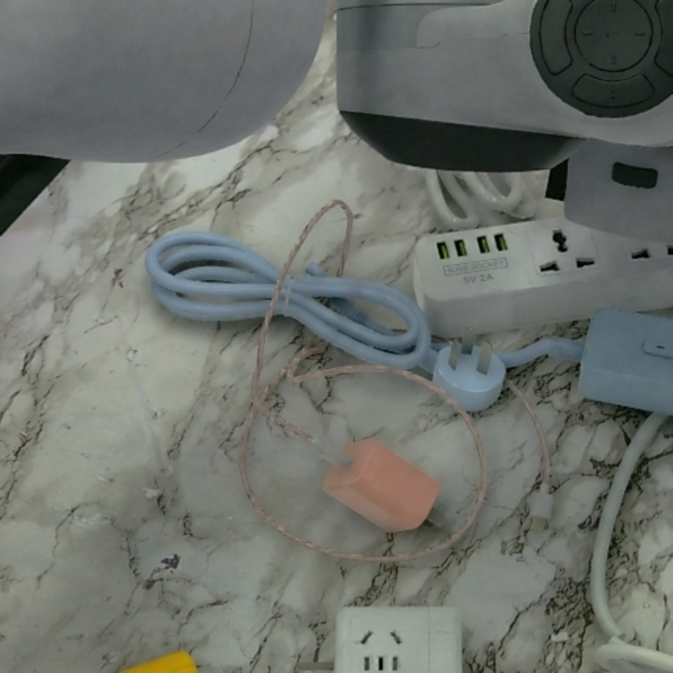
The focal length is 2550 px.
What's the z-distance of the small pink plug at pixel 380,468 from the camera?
The camera is 1.24 meters from the small pink plug at pixel 380,468.
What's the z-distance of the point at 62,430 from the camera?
It's 1.33 meters away.
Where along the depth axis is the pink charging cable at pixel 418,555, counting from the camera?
It's roughly 1.27 meters from the lens.
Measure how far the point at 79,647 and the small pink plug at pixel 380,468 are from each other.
Roughly 0.17 meters.
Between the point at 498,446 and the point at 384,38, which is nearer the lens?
The nearer one is the point at 384,38.
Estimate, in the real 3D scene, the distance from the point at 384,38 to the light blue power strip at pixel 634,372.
Straight line: 0.28 meters.
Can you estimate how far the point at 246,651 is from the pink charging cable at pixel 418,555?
Estimated: 0.10 meters.
